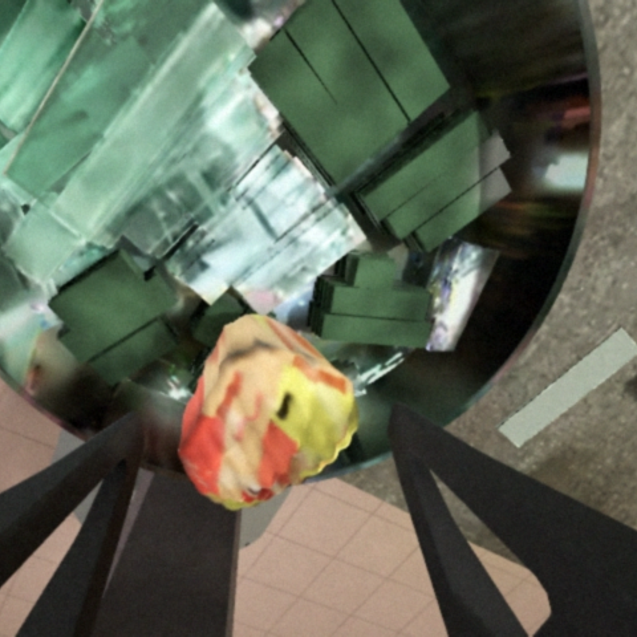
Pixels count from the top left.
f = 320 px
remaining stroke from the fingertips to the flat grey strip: 8.0 cm
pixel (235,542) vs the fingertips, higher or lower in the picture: lower
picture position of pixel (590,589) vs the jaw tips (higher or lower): lower
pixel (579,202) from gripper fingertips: 13.0 cm
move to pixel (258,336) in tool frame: 0.2 cm to the left, then 2.9 cm up, then 1.0 cm forward
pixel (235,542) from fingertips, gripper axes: 3.5 cm to the left, then 27.9 cm down, then 10.8 cm forward
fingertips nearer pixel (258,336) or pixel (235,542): pixel (258,336)
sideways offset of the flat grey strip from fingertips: 20.2 cm to the right
